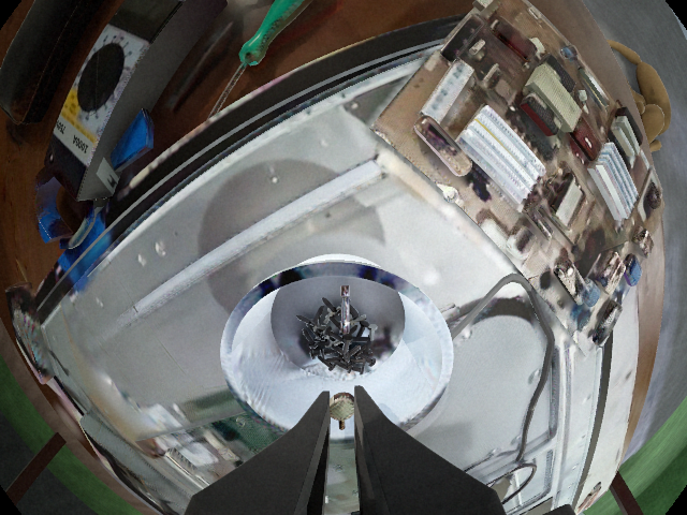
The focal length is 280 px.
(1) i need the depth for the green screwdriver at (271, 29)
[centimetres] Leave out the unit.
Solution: 12.8
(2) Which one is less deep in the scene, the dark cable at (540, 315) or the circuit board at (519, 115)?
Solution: circuit board
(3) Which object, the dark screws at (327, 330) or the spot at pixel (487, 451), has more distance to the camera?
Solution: spot at pixel (487, 451)
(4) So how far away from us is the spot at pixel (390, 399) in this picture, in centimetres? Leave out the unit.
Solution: 13.8
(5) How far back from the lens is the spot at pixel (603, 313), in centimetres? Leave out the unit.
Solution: 16.1
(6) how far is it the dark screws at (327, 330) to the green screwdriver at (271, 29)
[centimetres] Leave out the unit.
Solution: 18.2
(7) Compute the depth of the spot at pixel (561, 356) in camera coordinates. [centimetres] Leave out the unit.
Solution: 17.3
